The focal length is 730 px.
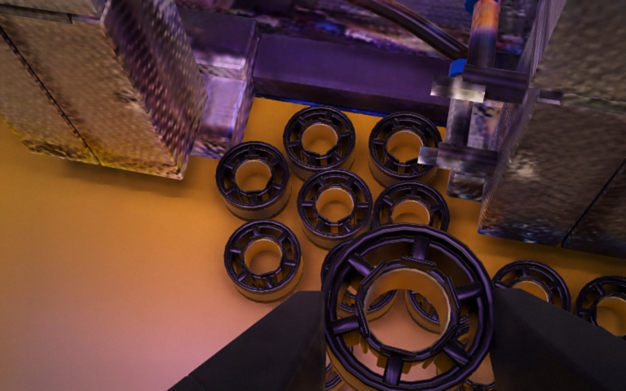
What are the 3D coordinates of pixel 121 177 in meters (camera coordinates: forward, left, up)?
(0.272, 0.071, 0.007)

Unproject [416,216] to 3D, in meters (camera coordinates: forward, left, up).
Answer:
(0.260, -0.037, -0.007)

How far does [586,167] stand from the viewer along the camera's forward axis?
182 mm

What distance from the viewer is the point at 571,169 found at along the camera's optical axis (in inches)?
7.29

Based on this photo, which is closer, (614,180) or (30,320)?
(614,180)

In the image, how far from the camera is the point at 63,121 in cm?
22.5

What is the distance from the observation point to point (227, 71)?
0.850 ft

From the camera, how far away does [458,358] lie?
0.340 feet

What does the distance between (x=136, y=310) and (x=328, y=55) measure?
0.372 feet

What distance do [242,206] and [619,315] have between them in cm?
13.0

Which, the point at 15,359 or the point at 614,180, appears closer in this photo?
the point at 614,180

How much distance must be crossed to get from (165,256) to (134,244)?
1.3 centimetres

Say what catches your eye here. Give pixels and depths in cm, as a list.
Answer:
- black ring (337, 124): 26.6 cm

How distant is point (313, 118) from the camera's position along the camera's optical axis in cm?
26.7

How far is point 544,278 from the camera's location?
9.39 inches

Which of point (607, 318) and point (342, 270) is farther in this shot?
point (607, 318)

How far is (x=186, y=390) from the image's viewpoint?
71 mm

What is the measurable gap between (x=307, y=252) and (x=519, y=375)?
0.168 metres
